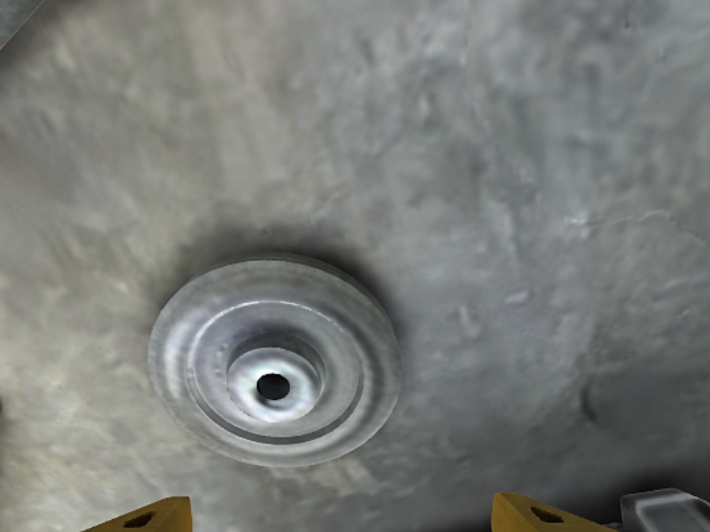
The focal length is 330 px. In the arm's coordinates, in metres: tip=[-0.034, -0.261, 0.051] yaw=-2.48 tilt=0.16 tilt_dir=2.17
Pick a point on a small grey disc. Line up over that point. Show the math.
Small grey disc: at (333, 319)
Where the gripper would land: (342, 399)
Gap right in the image ≈ -0.004 m
Gap up in the image ≈ 0.039 m
Image right, in the arm's axes = (cos(yaw), sin(yaw)) = (cos(-2.48), sin(-2.48)) = (-0.789, -0.614)
Image up, in the arm's axes = (-sin(yaw), cos(yaw)) = (0.614, -0.789)
Move = gap right * image right + gap up * image up = -0.004 * (-0.789, -0.614) + 0.039 * (0.614, -0.789) = (0.027, -0.028) m
New position = tip + move = (-0.034, -0.261) + (0.027, -0.028) = (-0.007, -0.289) m
Distance to move = sqrt(0.027^2 + (-0.028)^2) = 0.039 m
Already lined up (within 0.02 m)? 0.039 >= 0.02, so no
